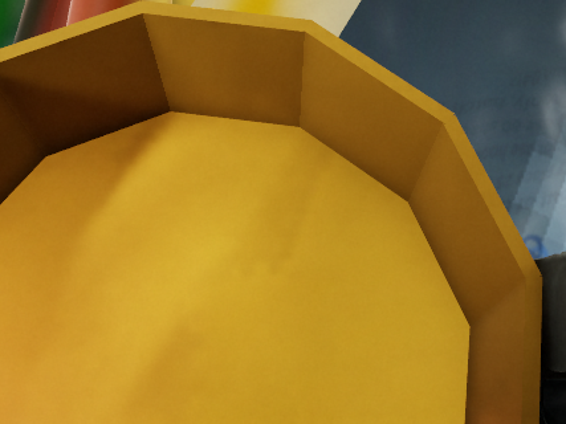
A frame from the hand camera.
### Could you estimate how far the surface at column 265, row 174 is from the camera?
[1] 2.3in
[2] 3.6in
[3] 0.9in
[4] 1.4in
[2]

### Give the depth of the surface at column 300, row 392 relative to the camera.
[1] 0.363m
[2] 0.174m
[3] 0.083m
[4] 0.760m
[3]

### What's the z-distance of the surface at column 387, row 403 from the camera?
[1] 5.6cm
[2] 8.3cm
[2]

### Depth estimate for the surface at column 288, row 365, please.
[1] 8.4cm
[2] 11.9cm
[1]

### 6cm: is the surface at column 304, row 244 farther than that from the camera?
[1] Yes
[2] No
[1]

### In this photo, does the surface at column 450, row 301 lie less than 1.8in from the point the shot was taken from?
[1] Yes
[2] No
[2]

